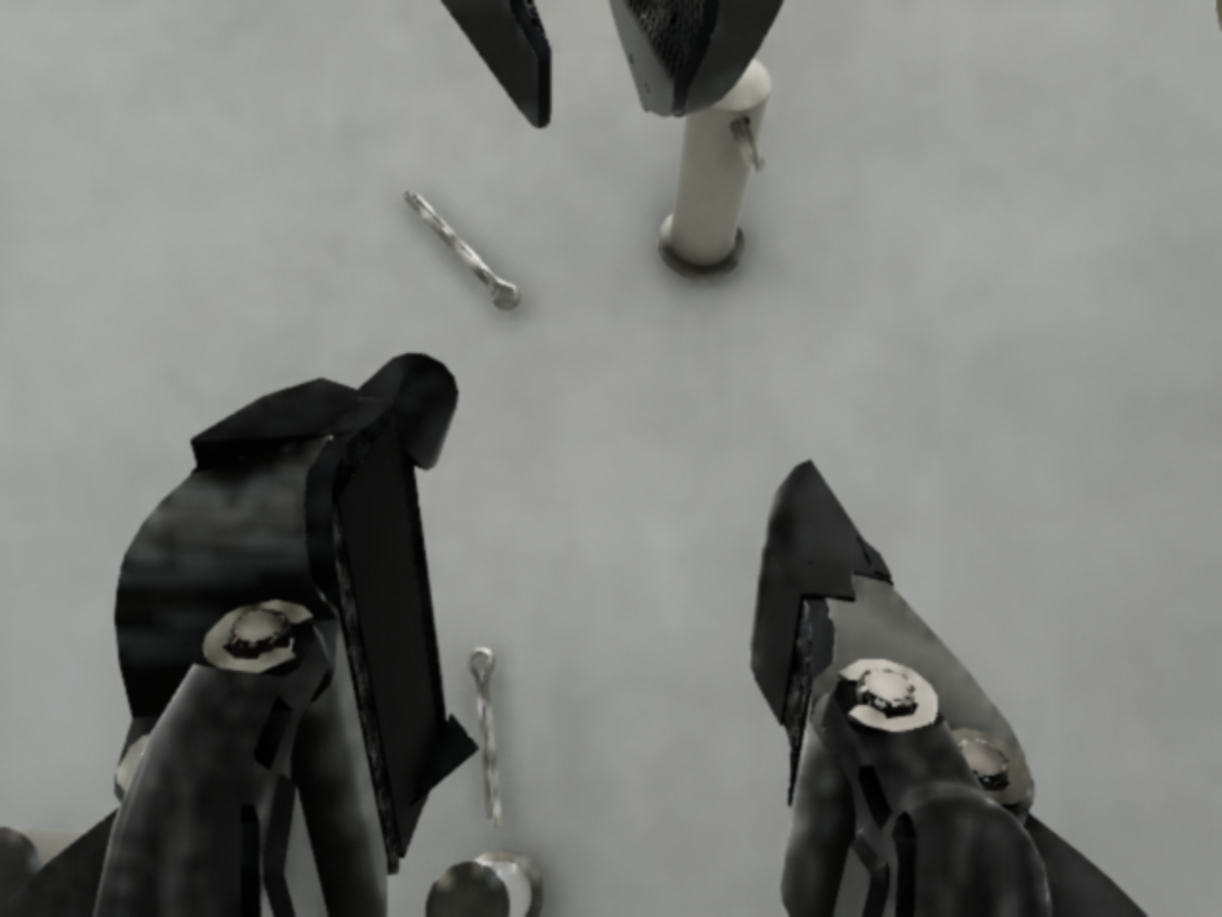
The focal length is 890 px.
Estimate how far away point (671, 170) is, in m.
0.289
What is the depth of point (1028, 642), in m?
0.228
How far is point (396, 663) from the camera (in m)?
0.106
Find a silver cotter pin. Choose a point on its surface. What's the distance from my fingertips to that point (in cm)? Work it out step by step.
Where the fingertips would meet: at (609, 510), depth ~ 13.3 cm
Silver cotter pin: at (487, 780), depth ~ 20.8 cm
Forward = object depth - fingertip depth = 20.8 - 13.3 = 7.5 cm
Right of the fingertips ~ -2.9 cm
Down from the fingertips ~ 6.8 cm
Straight-line distance = sqrt(forward**2 + right**2 + down**2) = sqrt(7.5**2 + (-2.9)**2 + 6.8**2) = 10.5 cm
